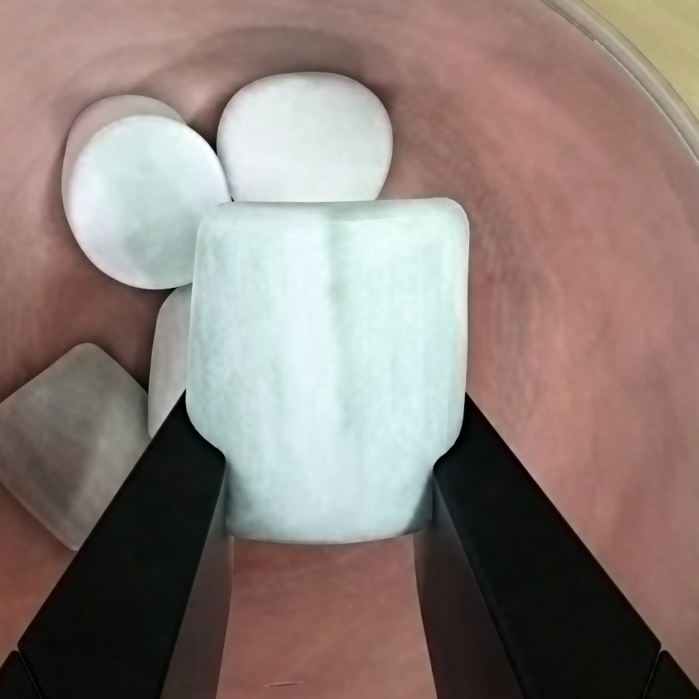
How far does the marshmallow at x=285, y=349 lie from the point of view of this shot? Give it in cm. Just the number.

7.8

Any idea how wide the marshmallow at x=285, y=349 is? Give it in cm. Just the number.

2.5

